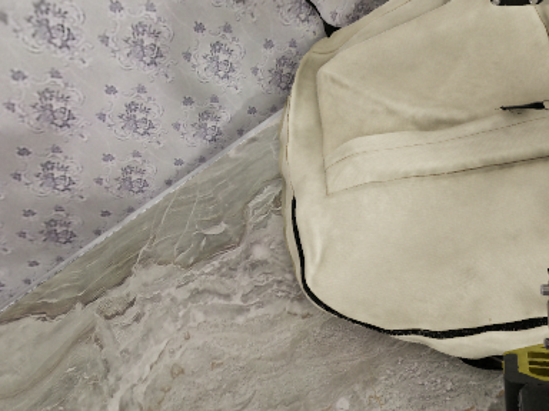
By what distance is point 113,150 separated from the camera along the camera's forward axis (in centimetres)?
52.7

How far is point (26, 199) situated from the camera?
0.520m

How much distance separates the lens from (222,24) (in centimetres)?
48.5

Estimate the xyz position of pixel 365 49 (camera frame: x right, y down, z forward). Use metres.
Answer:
(0.097, -0.167, 0.476)

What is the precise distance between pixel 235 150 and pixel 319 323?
258 mm

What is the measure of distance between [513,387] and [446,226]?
0.655 feet

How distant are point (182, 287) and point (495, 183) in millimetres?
325

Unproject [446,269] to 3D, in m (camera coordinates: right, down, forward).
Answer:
(0.135, 0.050, 0.349)

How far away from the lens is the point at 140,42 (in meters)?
0.461

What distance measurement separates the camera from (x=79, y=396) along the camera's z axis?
1.514ft

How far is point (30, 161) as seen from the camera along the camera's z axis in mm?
494

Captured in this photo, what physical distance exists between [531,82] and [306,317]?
11.79 inches

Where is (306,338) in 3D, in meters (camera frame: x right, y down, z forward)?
(0.029, 0.118, 0.396)

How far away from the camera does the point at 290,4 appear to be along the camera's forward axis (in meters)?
0.503

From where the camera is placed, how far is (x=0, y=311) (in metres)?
0.595

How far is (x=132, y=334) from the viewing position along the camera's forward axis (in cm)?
47.6

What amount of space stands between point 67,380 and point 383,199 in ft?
1.244

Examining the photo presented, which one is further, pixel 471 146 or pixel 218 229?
pixel 218 229

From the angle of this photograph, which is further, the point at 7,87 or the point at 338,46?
the point at 338,46

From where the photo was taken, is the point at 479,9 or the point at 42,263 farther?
the point at 42,263

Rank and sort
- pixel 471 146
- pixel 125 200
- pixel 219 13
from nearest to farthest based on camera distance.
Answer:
pixel 471 146, pixel 219 13, pixel 125 200

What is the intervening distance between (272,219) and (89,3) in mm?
273

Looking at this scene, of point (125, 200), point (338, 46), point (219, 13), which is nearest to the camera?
point (219, 13)
